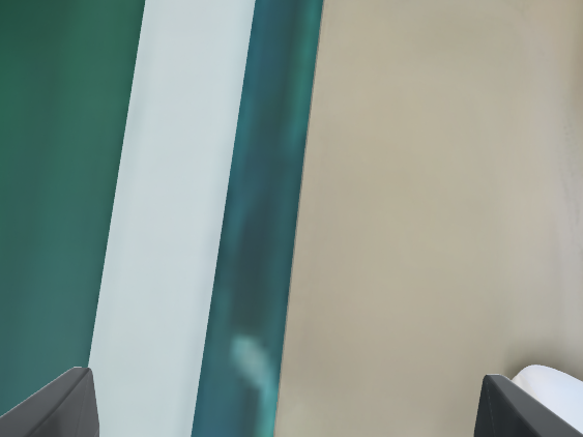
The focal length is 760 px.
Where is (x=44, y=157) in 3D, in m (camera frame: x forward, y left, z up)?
(0.252, 0.082, 0.020)

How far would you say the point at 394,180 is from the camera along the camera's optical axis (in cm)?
26.8

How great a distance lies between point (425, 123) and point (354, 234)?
4.8 cm

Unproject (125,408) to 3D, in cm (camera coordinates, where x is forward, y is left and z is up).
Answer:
(24.9, 5.4, -6.2)

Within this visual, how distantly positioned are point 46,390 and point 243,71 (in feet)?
0.566

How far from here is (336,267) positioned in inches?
10.36

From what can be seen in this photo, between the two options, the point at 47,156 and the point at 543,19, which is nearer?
the point at 47,156

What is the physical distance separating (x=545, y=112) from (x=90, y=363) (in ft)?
0.604

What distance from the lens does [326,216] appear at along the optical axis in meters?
0.263

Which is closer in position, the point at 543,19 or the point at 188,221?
the point at 188,221

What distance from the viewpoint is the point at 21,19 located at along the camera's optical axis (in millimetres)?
251

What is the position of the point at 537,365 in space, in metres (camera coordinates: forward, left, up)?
(0.276, -0.090, -0.053)

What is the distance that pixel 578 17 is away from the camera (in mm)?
283

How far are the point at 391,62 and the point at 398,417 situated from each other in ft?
0.411

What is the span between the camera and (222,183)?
257mm

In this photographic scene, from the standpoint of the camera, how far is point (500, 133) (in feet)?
0.906

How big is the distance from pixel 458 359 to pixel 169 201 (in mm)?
116

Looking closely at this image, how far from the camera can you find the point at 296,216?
0.867 feet

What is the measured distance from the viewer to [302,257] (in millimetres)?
261

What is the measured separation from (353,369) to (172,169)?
0.304 ft

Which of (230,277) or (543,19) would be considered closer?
(230,277)
